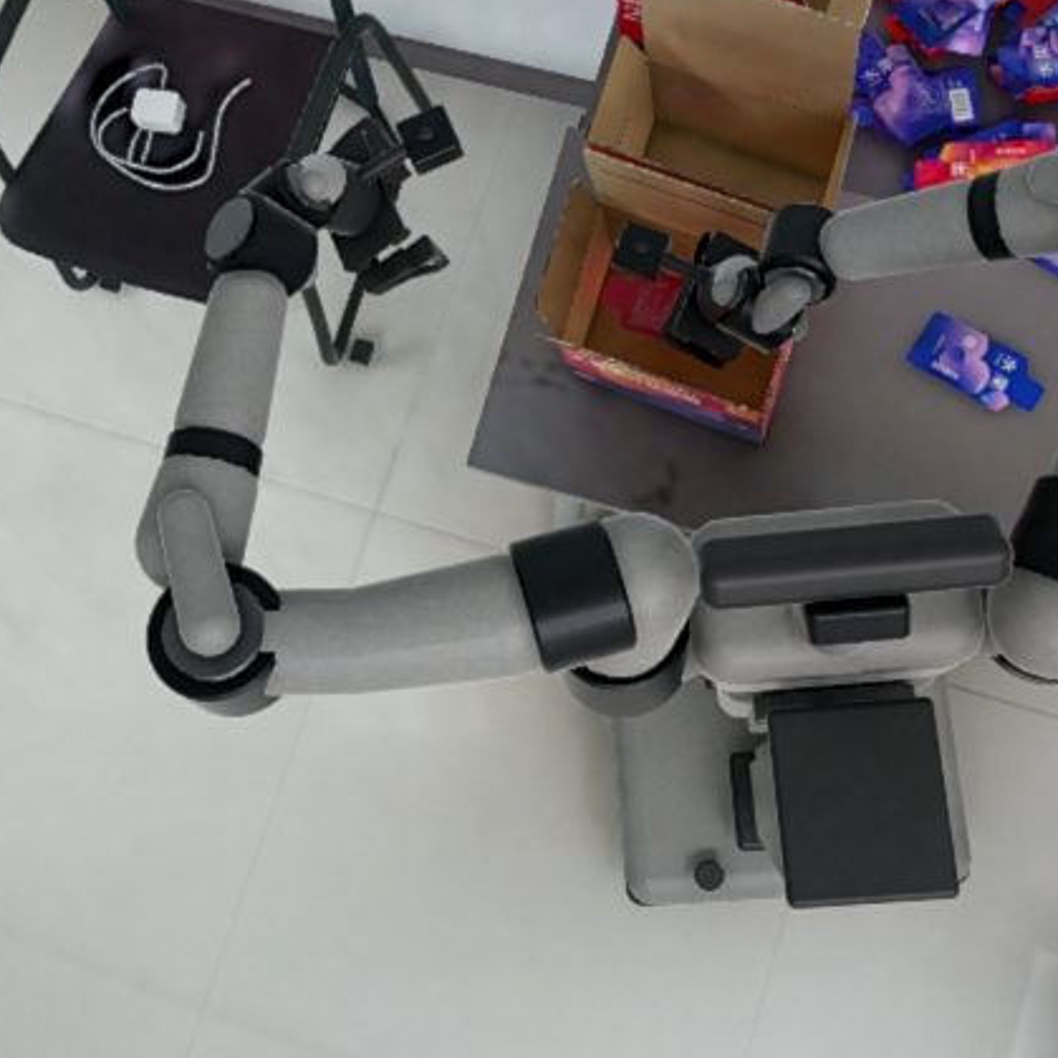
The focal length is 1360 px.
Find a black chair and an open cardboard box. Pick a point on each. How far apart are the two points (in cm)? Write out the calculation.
Black chair: at (188, 36), depth ≈ 200.9 cm
Open cardboard box: at (761, 117), depth ≈ 141.0 cm
Difference across the image ≈ 80.1 cm
Depth difference = 200.9 - 141.0 = 59.9 cm
Distance = √(difference across the image² + depth difference²) = √(80.1² + 59.9²) = 100.0 cm
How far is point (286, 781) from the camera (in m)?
2.160
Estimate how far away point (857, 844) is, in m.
0.875
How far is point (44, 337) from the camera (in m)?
2.394
